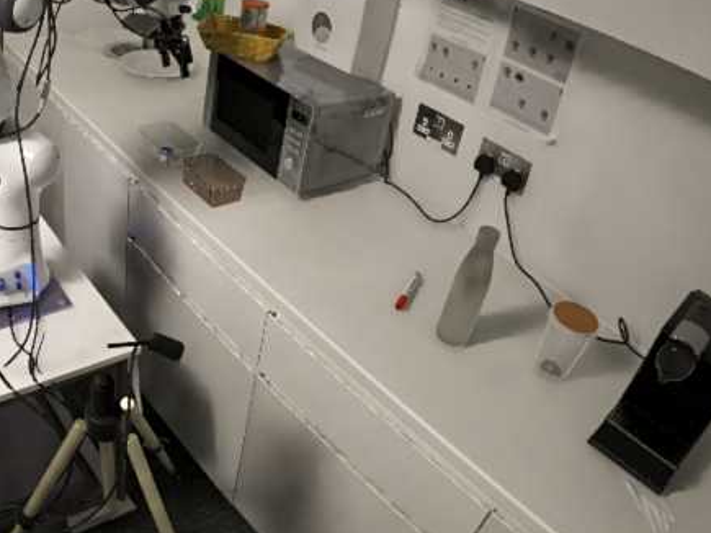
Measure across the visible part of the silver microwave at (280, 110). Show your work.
Real size ~ 52.4 cm
Edge pixels: (207, 73), (380, 161)
Size in pixels = sqrt((380 - 207)**2 + (161 - 73)**2) = 194 px
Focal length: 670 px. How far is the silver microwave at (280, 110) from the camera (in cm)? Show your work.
Distance from the camera = focal length * real size / size in pixels = 670 * 52.4 / 194 = 181.0 cm
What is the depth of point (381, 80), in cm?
174.1
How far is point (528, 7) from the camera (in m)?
1.350
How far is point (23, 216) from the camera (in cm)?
134.6
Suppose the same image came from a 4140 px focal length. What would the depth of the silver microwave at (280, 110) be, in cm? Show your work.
Distance from the camera = focal length * real size / size in pixels = 4140 * 52.4 / 194 = 1118.2 cm
